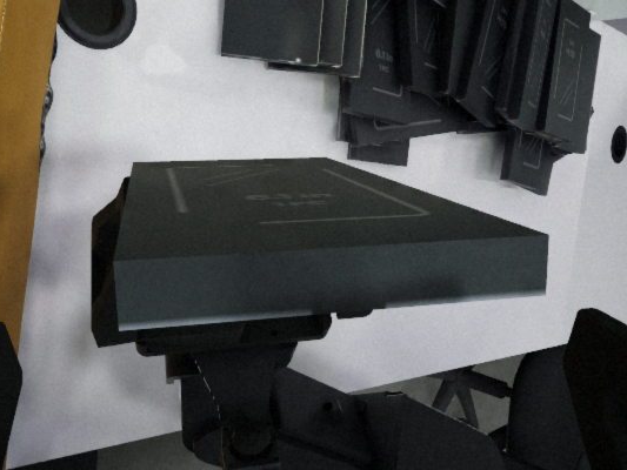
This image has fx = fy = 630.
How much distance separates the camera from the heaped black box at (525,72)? The depth is 30.0in.
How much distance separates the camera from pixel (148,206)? The depth is 6.9in.
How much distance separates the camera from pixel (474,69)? The depth is 28.6in.
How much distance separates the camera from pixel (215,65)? The depth is 24.0in.
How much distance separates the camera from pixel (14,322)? The depth is 17.5in.
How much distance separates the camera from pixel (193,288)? The depth is 4.8in.
